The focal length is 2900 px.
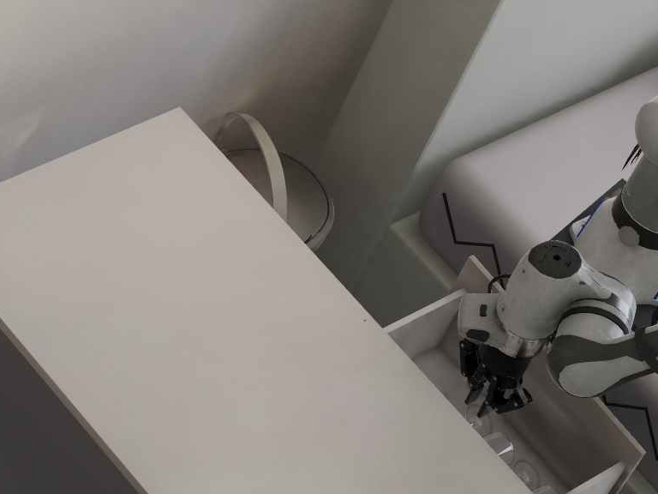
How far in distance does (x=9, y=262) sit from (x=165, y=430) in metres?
0.33

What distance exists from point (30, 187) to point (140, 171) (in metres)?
0.17

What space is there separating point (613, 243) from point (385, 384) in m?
0.44

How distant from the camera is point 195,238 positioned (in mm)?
4063

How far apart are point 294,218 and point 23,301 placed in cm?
95.6

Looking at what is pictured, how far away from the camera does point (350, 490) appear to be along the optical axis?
3.85 metres

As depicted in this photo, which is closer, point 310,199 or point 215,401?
point 215,401

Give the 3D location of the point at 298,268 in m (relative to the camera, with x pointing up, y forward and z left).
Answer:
(-0.030, 4.091, 0.043)

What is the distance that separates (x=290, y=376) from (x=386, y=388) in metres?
0.14

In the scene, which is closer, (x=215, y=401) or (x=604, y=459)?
(x=215, y=401)

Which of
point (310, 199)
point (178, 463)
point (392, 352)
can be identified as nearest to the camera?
point (178, 463)

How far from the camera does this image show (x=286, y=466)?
12.619ft

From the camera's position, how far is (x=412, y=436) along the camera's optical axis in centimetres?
395.5

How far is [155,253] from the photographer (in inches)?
158.25

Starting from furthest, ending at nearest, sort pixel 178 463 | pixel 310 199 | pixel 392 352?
pixel 310 199
pixel 392 352
pixel 178 463

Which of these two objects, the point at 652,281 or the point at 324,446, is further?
the point at 652,281

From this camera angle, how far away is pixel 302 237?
474.9cm

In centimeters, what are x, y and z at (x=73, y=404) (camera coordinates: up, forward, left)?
(-20.6, 379.7, 33.5)

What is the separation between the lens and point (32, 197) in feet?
13.16

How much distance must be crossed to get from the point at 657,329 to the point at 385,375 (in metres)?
0.40

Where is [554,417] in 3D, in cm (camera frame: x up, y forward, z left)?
(-24.7, 421.1, -32.7)

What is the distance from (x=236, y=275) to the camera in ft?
13.26

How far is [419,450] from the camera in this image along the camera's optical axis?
155.18 inches
